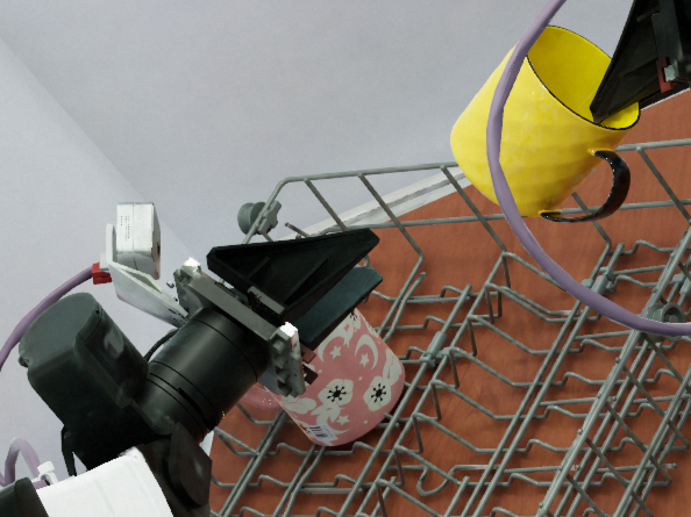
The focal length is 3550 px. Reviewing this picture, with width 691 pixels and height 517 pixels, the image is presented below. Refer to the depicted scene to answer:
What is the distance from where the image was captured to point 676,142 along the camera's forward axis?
236.7cm

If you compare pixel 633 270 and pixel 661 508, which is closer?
pixel 661 508

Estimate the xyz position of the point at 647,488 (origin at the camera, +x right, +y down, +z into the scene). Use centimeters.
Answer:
(19.3, 14.7, 226.5)

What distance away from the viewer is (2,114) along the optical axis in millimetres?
2672

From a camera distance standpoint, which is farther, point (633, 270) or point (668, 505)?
point (633, 270)

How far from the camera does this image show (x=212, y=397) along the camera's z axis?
85.18 inches

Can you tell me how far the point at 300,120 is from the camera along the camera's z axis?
2724 mm

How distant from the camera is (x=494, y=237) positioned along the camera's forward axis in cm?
255.3

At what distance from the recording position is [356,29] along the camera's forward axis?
2656 millimetres

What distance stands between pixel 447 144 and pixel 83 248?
29.0 centimetres

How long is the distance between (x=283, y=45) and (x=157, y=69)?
0.103m

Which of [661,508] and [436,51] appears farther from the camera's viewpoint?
[436,51]

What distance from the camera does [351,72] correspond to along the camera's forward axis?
2.685 m

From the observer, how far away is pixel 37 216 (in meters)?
2.663

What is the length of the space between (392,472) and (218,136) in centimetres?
39.0

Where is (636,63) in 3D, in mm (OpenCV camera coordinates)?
(177, -119, 2154)

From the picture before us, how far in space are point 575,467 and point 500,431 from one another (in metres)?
0.111
